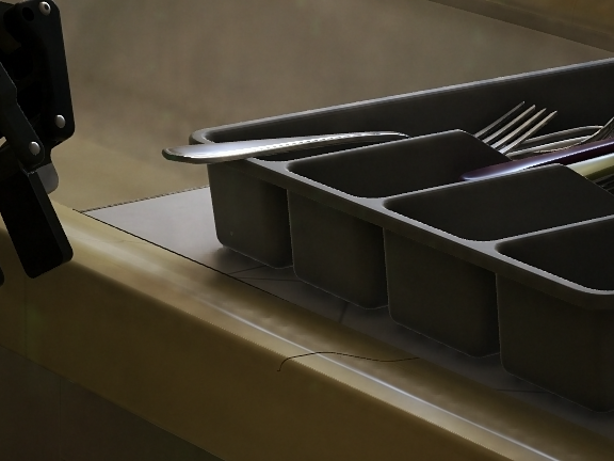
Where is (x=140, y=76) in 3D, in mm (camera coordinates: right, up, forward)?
(-116, 108, 1963)

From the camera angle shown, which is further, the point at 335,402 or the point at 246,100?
the point at 246,100

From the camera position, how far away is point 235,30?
74.53 inches

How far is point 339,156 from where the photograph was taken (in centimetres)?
112.0

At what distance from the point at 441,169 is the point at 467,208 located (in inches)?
2.83

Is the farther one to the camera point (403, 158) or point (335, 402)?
point (403, 158)

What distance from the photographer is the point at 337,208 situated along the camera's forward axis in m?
1.064

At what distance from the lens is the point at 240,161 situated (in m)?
1.112

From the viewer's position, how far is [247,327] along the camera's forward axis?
103.7 cm

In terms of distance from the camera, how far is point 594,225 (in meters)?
1.034

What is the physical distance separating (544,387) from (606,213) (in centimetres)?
14.7

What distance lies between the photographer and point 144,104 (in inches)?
77.10

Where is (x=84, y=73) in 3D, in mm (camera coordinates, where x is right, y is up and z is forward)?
(-159, 113, 2013)

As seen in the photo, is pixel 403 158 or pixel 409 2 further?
pixel 409 2

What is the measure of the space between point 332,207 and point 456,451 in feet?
0.555

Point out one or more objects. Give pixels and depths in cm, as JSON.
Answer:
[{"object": "silver utensil", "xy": [254, 149], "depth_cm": 111.7}]

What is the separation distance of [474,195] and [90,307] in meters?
0.156

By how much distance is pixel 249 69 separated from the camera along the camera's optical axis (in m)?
1.876
